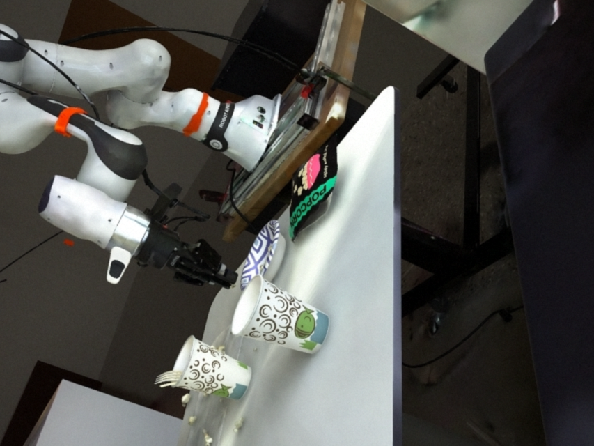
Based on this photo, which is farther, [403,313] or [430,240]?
[403,313]

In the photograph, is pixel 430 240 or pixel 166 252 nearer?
pixel 166 252

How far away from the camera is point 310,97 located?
146.0 cm

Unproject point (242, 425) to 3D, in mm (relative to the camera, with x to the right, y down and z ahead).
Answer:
(-86, 321, 1049)

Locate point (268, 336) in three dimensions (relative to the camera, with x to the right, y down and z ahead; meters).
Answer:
(-0.038, 0.150, 0.876)

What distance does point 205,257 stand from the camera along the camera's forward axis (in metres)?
1.139

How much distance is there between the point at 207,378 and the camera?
1.073 meters

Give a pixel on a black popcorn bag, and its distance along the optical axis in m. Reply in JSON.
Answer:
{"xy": [315, 196], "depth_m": 1.077}

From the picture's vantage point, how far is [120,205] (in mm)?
1131

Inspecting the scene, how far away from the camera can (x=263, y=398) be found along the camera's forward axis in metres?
1.015

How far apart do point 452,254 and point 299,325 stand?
966mm

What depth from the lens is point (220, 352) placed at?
1105 millimetres

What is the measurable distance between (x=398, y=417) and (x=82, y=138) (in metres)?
0.782

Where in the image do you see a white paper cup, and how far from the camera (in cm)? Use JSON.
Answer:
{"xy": [289, 314], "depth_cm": 87.6}

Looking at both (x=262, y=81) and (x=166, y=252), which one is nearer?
(x=166, y=252)

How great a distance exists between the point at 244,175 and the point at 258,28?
15.56 inches

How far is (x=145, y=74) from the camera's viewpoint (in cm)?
149.7

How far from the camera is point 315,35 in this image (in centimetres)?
179.3

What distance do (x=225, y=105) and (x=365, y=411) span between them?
3.480 feet
